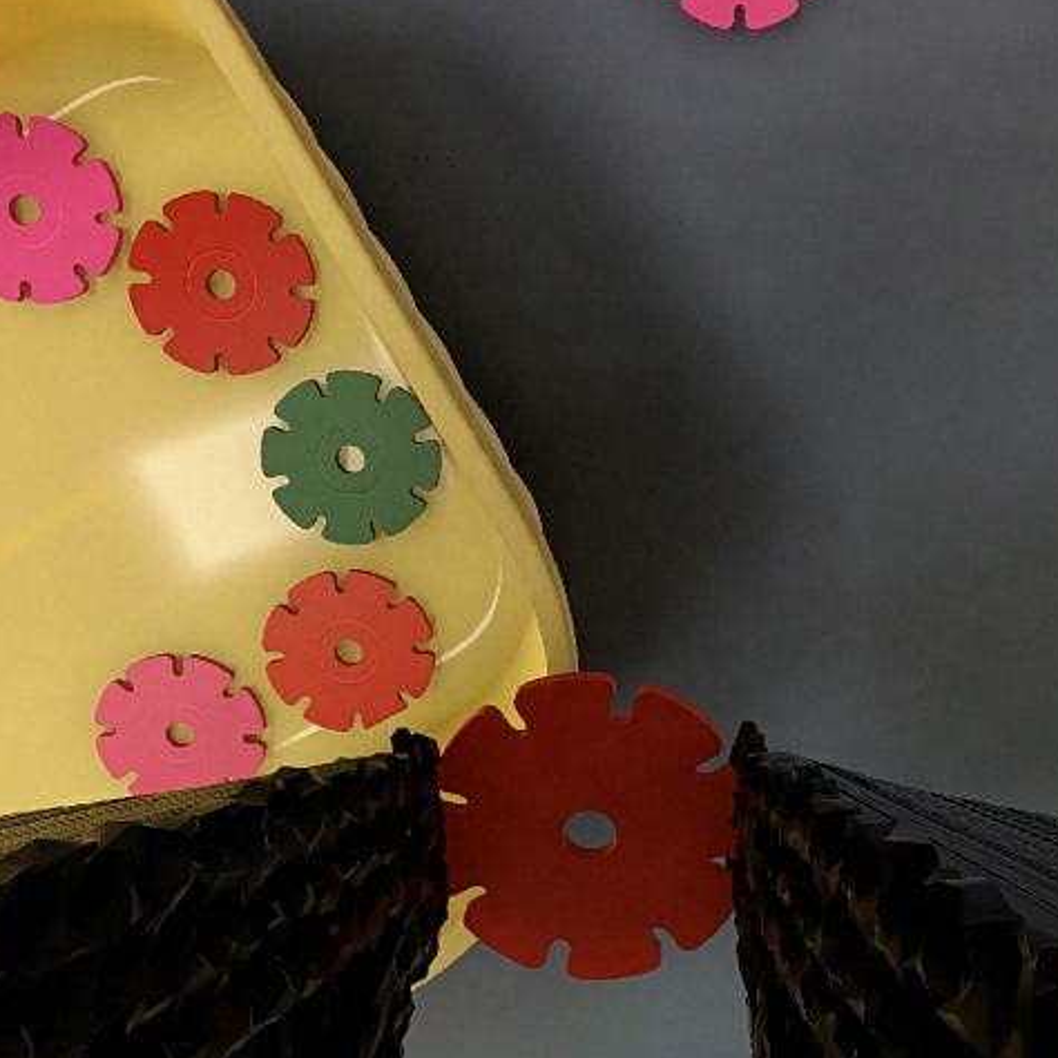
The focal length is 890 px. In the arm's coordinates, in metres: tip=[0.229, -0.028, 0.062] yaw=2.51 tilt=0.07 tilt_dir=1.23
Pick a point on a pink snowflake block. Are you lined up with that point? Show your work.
Pink snowflake block: pixel (34, 257)
Going straight down, the gripper lands at: (616, 554)
Gap right in the image ≈ -0.103 m
Gap up in the image ≈ 0.058 m
Image right, in the arm's axes = (cos(yaw), sin(yaw)) = (cos(2.51), sin(2.51)) = (-0.807, 0.590)
Image up, in the arm's axes = (-sin(yaw), cos(yaw)) = (-0.590, -0.807)
Move = gap right × image right + gap up × image up = -0.103 × (-0.807, 0.590) + 0.058 × (-0.590, -0.807) = (0.049, -0.108) m
New position = tip + move = (0.229, -0.028) + (0.049, -0.108) = (0.278, -0.136) m
Distance to move = √(0.049² + (-0.108)²) = 0.119 m
Lined up (within 0.02 m)? 0.119 ≥ 0.02, so no
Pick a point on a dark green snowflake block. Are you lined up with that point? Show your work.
Dark green snowflake block: pixel (286, 454)
Going straight down, the gripper lands at: (616, 554)
Gap right in the image ≈ -0.061 m
Gap up in the image ≈ 0.022 m
Image right, in the arm's axes = (cos(yaw), sin(yaw)) = (cos(2.51), sin(2.51)) = (-0.807, 0.590)
Image up, in the arm's axes = (-sin(yaw), cos(yaw)) = (-0.590, -0.807)
Move = gap right × image right + gap up × image up = -0.061 × (-0.807, 0.590) + 0.022 × (-0.590, -0.807) = (0.036, -0.054) m
New position = tip + move = (0.229, -0.028) + (0.036, -0.054) = (0.265, -0.082) m
Distance to move = √(0.036² + (-0.054)²) = 0.065 m
Lined up (within 0.02 m)? 0.065 ≥ 0.02, so no
